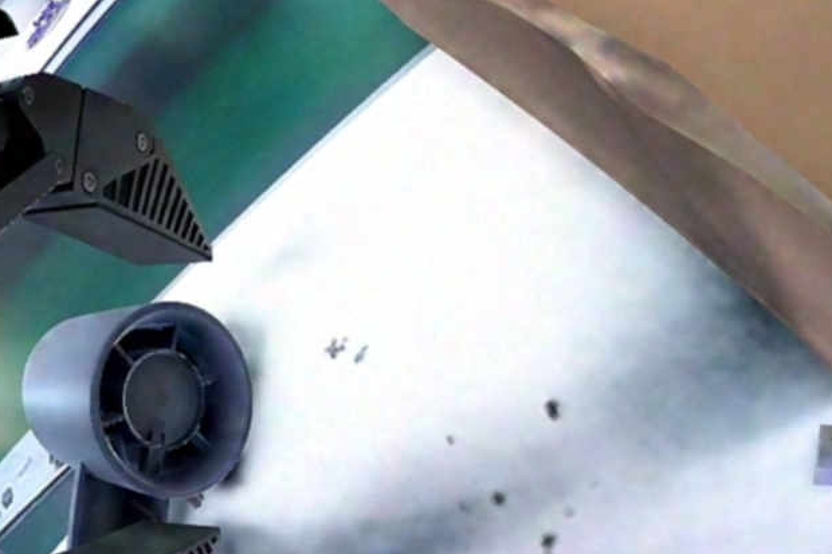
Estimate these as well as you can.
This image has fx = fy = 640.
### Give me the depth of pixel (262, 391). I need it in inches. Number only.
8.2

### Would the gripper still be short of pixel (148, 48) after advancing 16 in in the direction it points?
no

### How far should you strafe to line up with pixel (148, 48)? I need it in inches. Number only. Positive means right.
-5.8

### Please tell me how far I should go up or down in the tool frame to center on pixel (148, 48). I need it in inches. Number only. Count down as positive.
-9.6

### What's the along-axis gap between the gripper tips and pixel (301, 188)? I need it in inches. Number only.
1.4

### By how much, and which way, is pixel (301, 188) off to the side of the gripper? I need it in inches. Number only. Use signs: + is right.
+1.0

